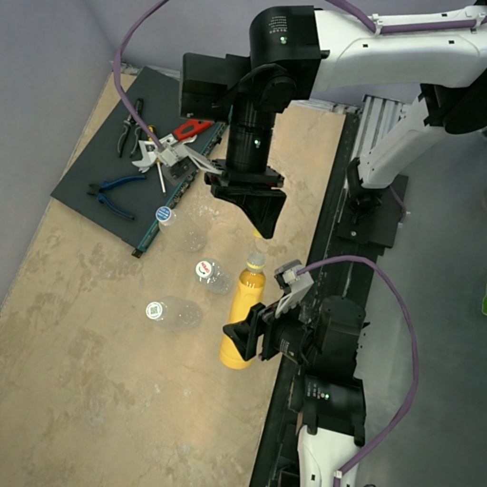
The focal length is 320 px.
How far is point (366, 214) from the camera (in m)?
0.719
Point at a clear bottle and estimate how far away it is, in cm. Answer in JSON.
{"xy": [187, 237], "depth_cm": 66.8}
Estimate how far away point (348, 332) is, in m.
0.386
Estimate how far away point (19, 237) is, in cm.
83.5
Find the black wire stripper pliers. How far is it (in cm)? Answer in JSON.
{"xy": [126, 127], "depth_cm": 84.2}
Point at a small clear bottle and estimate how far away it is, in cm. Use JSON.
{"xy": [223, 287], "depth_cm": 68.9}
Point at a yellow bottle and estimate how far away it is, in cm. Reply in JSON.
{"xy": [251, 288], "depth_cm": 51.4}
